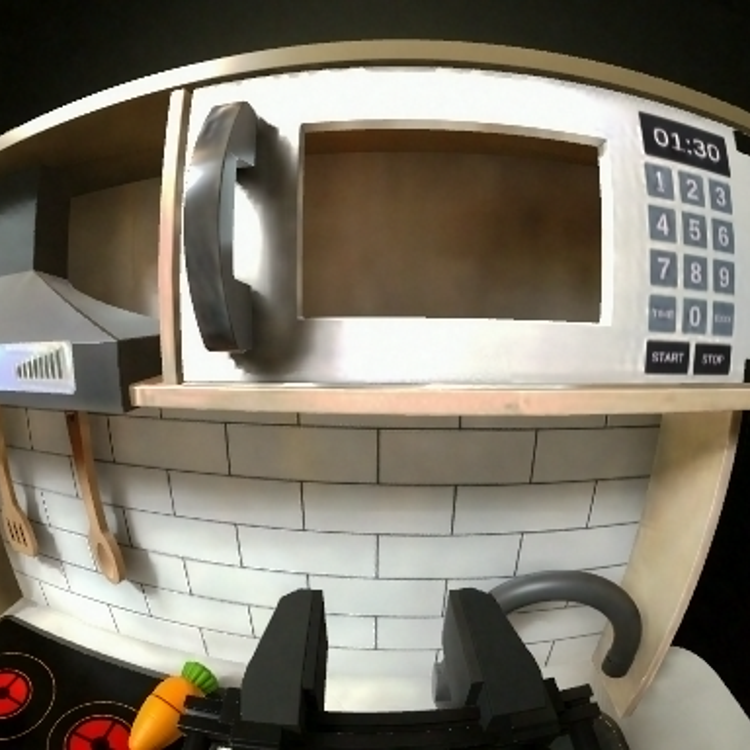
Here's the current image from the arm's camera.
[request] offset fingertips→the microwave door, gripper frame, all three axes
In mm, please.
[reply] Go 40 millimeters to the right, 100 millimeters up and 73 millimeters forward.
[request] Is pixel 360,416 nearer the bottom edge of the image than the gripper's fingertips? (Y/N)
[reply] N.
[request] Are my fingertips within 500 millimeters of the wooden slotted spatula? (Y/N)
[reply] Y.
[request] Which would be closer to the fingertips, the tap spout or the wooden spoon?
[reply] The closer one is the tap spout.
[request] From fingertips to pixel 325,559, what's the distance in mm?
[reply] That's about 172 millimeters.
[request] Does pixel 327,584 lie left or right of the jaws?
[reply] Left, no doubt.
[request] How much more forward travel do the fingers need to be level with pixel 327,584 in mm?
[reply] 131 millimeters forward.
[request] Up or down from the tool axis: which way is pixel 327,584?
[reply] In the gripper's own frame, the vertical direction toward pixel 327,584 is down.
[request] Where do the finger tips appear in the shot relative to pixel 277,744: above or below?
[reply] The finger tips appear above pixel 277,744 in the shot.
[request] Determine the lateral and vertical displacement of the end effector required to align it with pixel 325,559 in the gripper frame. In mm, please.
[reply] To line the gripper up with pixel 325,559 in its own frame, it should move 34 millimeters to the left and 102 millimeters down.
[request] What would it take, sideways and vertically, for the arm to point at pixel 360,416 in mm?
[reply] 9 millimeters to the left and 1 millimeter up.
